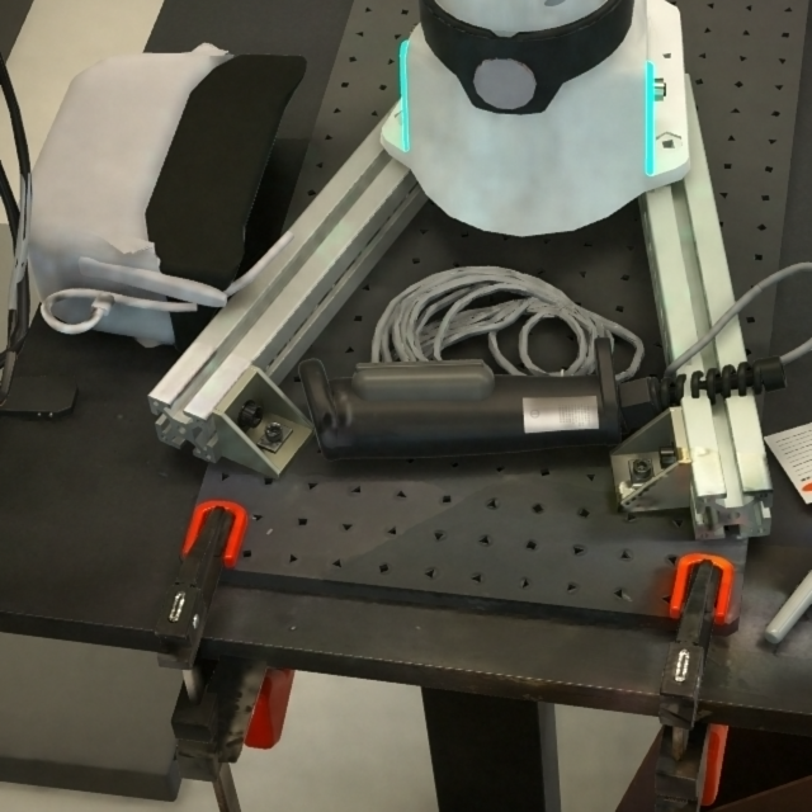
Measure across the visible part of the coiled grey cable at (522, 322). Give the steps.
Actual span ≈ 14.2 cm
Edge pixels: (385, 310), (630, 332)
Apparent span = √((630 − 385)² + (332 − 310)²) = 246 px
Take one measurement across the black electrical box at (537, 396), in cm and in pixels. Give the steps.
Actual span ≈ 20.6 cm
Edge pixels: (309, 414), (683, 385)
Apparent span = √((683 − 309)² + (414 − 385)²) = 375 px
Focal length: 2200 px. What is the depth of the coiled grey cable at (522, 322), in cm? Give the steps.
Depth = focal length × actual span / apparent span = 2200 × 14.2 / 246 = 127.0 cm
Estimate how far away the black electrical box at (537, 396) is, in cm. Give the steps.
Depth = focal length × actual span / apparent span = 2200 × 20.6 / 375 = 120.9 cm
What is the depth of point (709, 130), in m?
1.390
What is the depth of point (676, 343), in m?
1.224
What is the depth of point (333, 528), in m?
1.208
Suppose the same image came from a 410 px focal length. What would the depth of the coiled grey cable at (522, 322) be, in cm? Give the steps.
Depth = focal length × actual span / apparent span = 410 × 14.2 / 246 = 23.7 cm
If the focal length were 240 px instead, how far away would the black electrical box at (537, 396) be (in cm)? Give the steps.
Depth = focal length × actual span / apparent span = 240 × 20.6 / 375 = 13.2 cm
